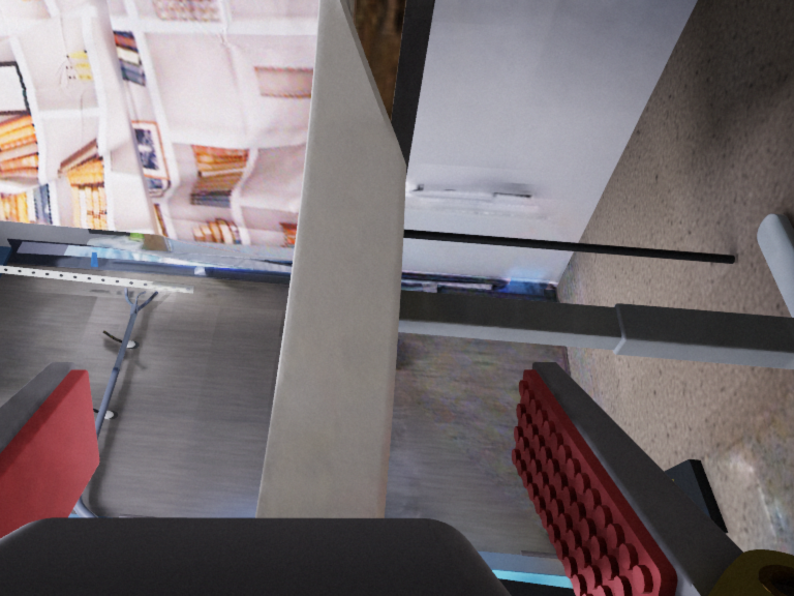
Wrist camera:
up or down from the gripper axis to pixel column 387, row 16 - up
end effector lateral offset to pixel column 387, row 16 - 3.4 cm right
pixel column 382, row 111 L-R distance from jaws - 1.6 cm right
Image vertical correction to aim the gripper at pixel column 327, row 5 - up
